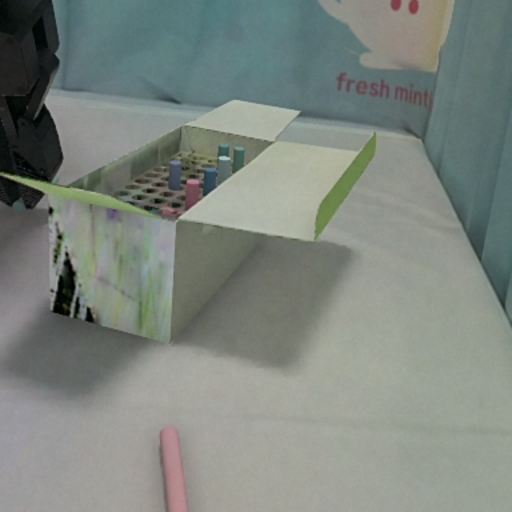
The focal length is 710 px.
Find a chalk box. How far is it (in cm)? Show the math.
Position in the image: (143, 227)
Edges: (49, 265), (361, 175)
Size in the image = √((361 − 49)² + (265 − 175)²) = 325 px
True size ≈ 18.9 cm
Distance = focal length × true size ÷ size in the image = 710 × 18.9 ÷ 325 = 41.3 cm
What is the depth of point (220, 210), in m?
0.387
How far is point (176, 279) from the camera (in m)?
0.389
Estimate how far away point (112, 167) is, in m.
0.453
